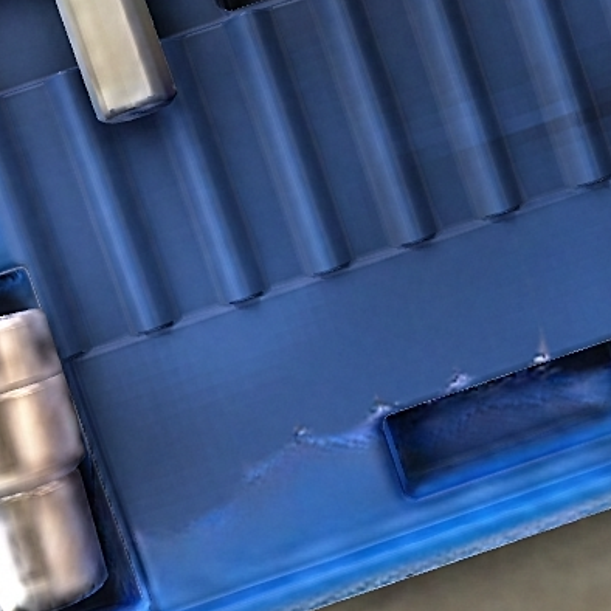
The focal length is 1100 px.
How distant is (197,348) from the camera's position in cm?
15.3

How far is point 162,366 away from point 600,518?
0.248 ft

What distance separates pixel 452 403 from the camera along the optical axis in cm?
16.2

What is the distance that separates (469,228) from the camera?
0.151m

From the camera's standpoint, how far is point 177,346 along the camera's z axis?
15.3cm

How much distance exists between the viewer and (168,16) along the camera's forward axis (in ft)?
0.497

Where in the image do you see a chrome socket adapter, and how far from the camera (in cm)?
[16,372], 14.5 cm

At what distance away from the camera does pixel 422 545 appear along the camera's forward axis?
0.151m

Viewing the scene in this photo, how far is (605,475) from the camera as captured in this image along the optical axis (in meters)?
0.150

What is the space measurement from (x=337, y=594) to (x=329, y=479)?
0.015 m

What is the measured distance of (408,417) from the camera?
0.162 meters

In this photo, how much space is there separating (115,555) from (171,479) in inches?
0.60

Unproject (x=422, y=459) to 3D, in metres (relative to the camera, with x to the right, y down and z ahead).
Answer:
(0.017, 0.023, 0.163)

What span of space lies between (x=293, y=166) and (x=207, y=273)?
0.019 meters

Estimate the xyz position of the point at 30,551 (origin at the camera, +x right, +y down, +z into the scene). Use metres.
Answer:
(-0.036, 0.032, 0.147)
